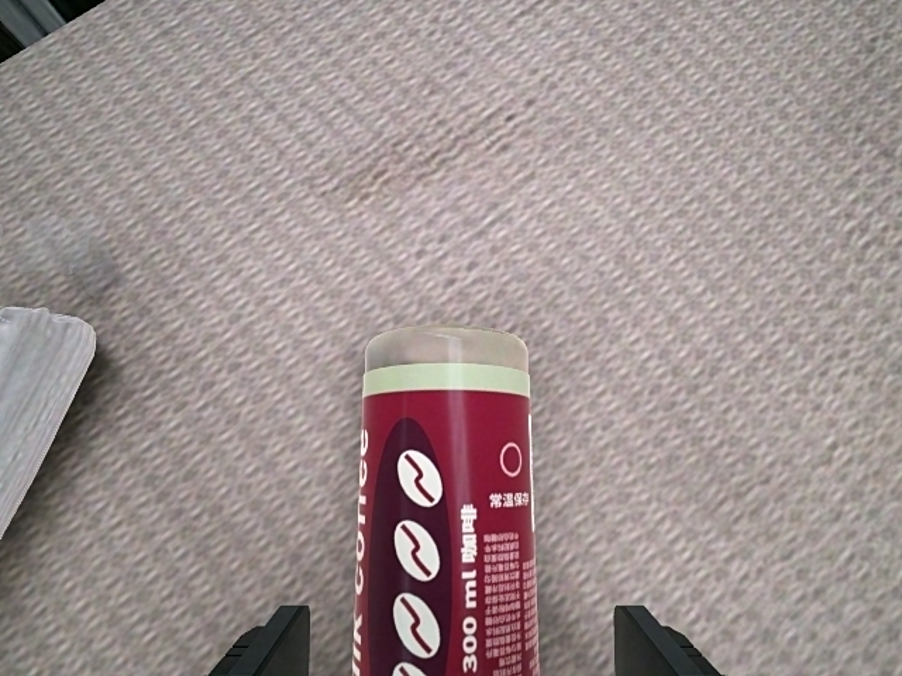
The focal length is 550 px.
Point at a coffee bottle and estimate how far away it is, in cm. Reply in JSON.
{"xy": [454, 437], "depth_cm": 14.8}
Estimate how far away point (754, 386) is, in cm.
20.5
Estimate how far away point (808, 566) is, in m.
0.191
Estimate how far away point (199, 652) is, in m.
0.185
